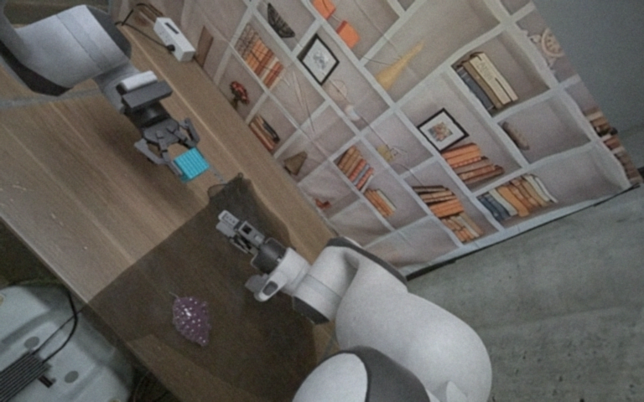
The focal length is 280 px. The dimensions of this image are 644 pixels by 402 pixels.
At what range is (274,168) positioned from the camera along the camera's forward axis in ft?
3.65

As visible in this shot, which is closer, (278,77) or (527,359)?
(527,359)

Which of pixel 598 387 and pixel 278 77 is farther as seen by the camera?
pixel 278 77

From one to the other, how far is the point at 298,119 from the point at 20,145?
708 mm

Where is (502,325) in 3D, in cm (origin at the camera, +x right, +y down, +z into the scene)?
(54.3, 37.4, 84.0)

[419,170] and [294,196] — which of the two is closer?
[419,170]

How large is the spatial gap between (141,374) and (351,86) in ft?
4.85

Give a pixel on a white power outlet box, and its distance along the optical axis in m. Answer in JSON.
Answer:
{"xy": [163, 28], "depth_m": 0.983}

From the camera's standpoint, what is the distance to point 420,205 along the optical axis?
0.98 meters

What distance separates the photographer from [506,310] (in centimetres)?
87.2

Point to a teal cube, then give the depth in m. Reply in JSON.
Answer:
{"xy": [192, 159], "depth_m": 0.631}

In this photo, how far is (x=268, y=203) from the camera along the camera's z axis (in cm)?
101.7

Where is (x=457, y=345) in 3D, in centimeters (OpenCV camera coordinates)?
(11.2, 12.0, 23.2)

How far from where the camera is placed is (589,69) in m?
1.17

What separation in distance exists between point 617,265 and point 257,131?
47.19 inches

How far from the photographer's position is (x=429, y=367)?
22.4 centimetres

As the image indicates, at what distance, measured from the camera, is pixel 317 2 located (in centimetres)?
77.2

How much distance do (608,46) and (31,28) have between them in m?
1.78

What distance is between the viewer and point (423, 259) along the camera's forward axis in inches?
42.81
